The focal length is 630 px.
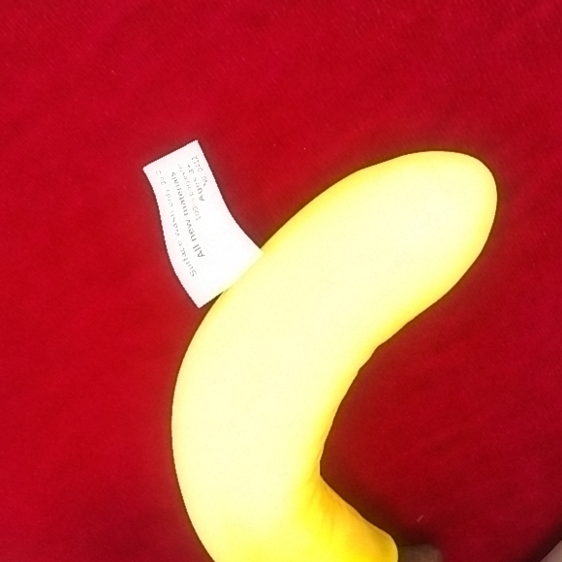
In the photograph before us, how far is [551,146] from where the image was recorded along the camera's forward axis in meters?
0.192

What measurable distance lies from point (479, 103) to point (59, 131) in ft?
0.384

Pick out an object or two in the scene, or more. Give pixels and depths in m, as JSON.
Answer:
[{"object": "yellow plush banana", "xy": [234, 364], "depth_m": 0.171}]

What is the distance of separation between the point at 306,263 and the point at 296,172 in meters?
0.040

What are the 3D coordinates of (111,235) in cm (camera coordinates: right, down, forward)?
(-5.4, -1.4, 19.9)

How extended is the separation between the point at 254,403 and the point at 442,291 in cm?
5.7

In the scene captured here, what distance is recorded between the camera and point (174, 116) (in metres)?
0.184

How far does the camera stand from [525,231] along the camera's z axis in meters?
0.203

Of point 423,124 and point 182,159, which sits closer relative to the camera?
point 182,159

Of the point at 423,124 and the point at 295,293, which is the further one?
the point at 423,124

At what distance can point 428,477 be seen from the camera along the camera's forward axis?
0.819ft

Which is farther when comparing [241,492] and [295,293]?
[241,492]

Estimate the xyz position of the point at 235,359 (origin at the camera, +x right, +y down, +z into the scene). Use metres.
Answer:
(-0.012, 0.022, 0.171)

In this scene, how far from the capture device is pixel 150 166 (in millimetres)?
167

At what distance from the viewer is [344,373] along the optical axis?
0.570 feet

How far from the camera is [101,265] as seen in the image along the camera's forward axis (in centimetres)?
20.4

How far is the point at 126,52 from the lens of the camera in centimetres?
17.6

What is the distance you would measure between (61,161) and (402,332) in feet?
0.402
